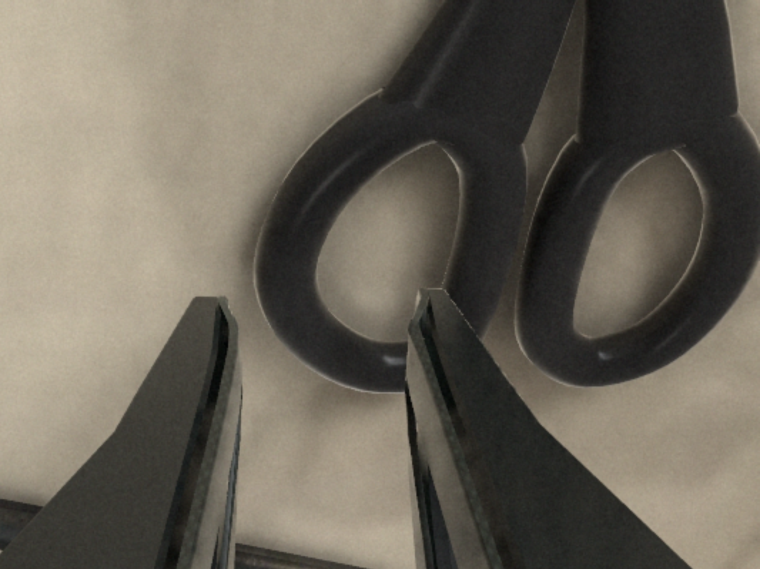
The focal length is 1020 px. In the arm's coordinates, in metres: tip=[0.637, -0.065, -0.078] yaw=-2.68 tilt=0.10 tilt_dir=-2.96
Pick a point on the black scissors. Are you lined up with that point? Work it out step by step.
Black scissors: at (676, 103)
Spot straight below the gripper: (316, 273)
Offset right in the picture ≈ 0.044 m
Offset up in the picture ≈ 0.028 m
Picture right, in the arm's axes = (cos(yaw), sin(yaw)) = (cos(-2.68), sin(-2.68)) = (-0.895, -0.445)
Picture up, in the arm's axes = (-sin(yaw), cos(yaw)) = (0.445, -0.895)
Move = offset right * picture right + offset up * picture up = 0.044 * (-0.895, -0.445) + 0.028 * (0.445, -0.895) = (-0.027, -0.045) m
Target = tip + move = (0.637, -0.065) + (-0.027, -0.045) = (0.610, -0.110) m
Length of the move = sqrt((-0.027)^2 + (-0.045)^2) = 0.052 m
Lined up (within 0.02 m)? 0.052 >= 0.02, so no
